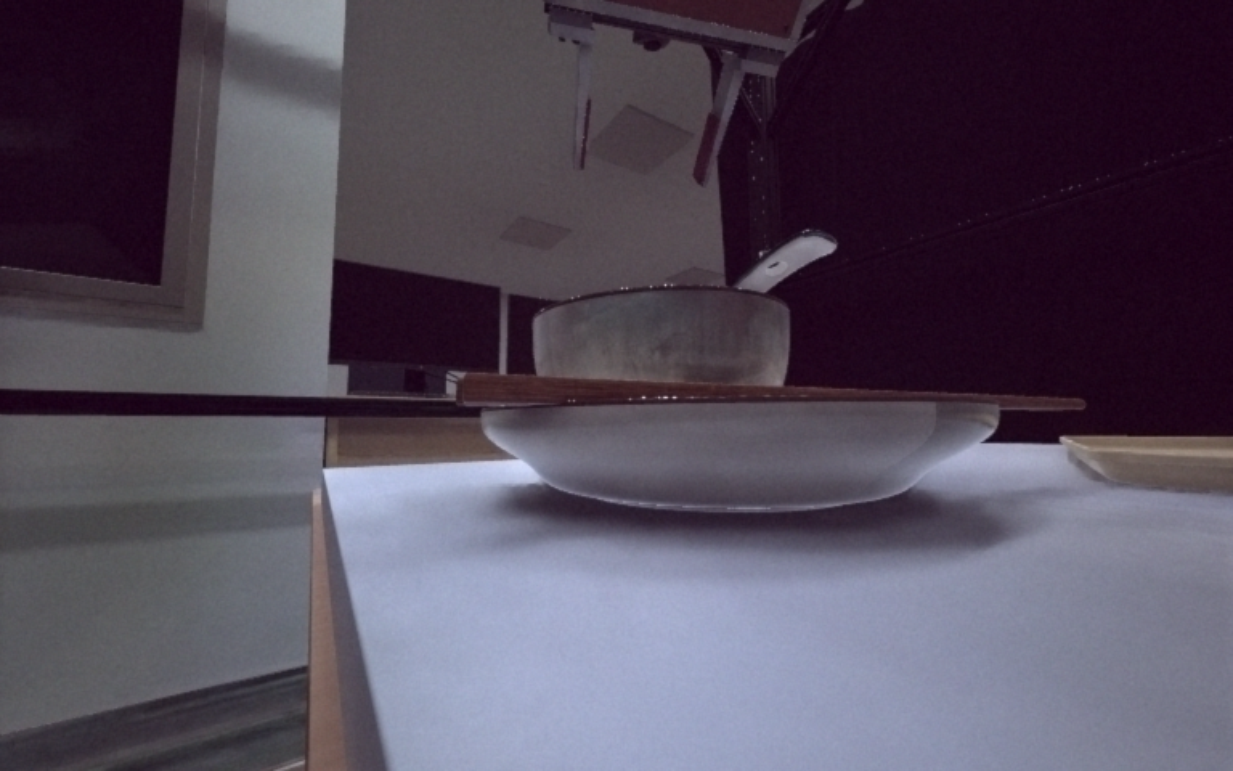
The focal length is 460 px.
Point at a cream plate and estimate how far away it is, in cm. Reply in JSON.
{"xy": [771, 439], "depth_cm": 10.1}
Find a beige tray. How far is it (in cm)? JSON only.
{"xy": [1142, 460], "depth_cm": 18.6}
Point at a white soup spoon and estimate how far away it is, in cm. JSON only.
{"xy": [795, 257], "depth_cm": 15.9}
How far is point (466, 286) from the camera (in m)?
1.833
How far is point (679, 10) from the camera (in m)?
0.260
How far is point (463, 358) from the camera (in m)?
1.802
